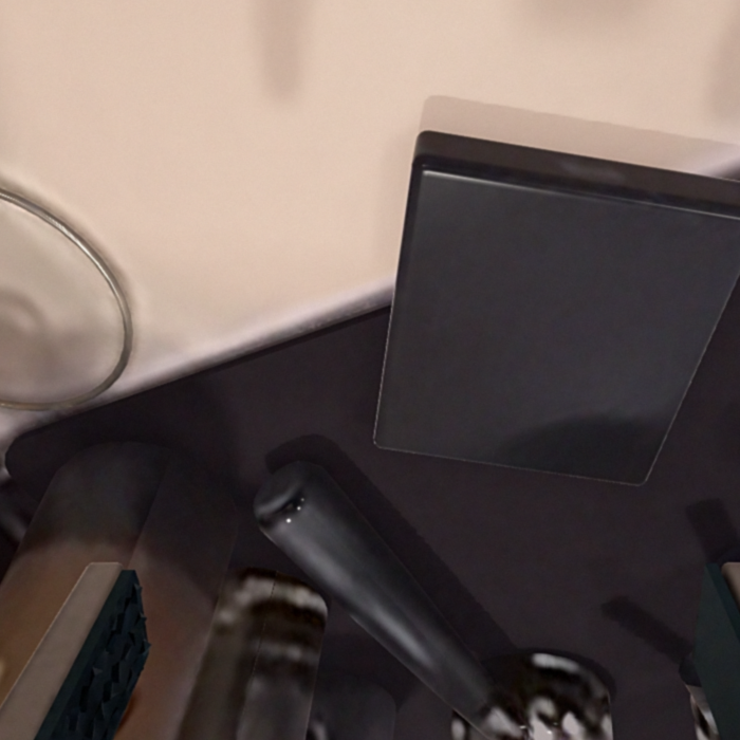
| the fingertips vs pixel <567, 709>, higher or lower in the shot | higher |
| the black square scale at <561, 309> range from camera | 9.4 inches |
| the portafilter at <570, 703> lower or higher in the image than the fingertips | lower |
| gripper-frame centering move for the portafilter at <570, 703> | 2.2 inches right and 6.9 inches down |
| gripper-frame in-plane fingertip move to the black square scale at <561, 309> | 1.4 inches right and 0.7 inches up |
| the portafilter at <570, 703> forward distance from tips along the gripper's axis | 6.1 inches |
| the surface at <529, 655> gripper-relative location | 1.6 inches right, 6.6 inches down and 6.8 inches forward |
